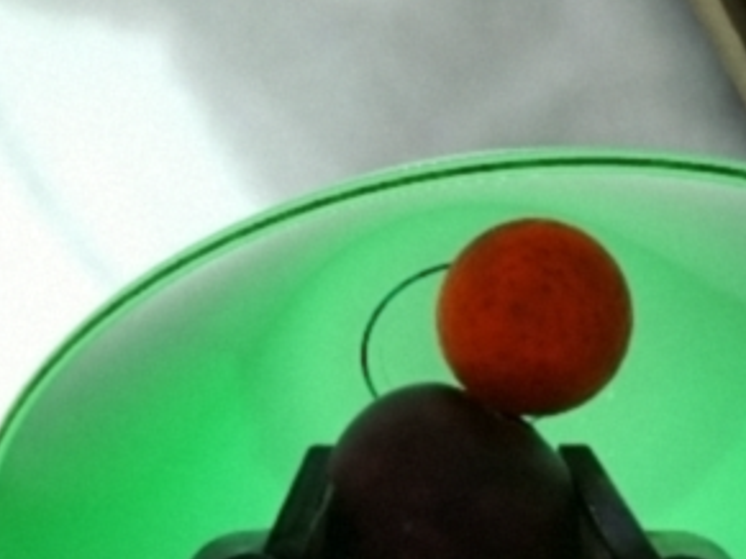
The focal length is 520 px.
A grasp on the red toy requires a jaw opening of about 4.0 centimetres.
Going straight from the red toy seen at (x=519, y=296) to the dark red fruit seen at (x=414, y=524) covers 4.2 centimetres.
